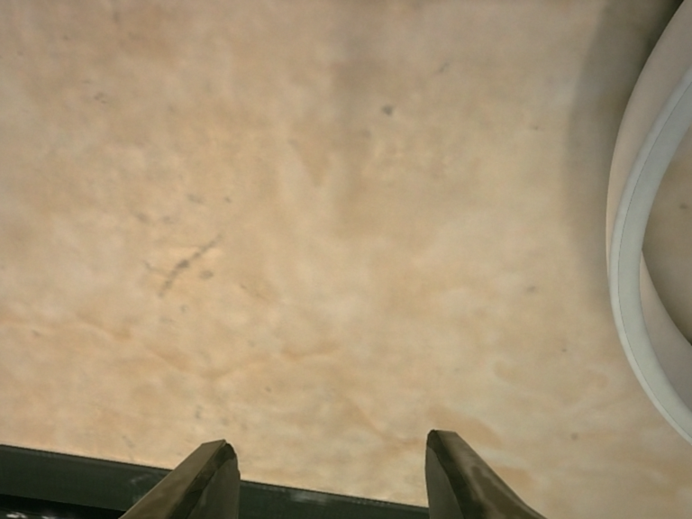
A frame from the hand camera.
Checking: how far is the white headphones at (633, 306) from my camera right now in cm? 20.8 cm
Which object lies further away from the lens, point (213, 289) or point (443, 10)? Point (213, 289)
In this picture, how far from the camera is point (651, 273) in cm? 24.1 cm
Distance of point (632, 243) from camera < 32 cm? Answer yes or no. Yes
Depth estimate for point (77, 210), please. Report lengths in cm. 24.4 cm
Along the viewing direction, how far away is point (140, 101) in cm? 22.2 cm
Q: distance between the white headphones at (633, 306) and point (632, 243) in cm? 2.0 cm
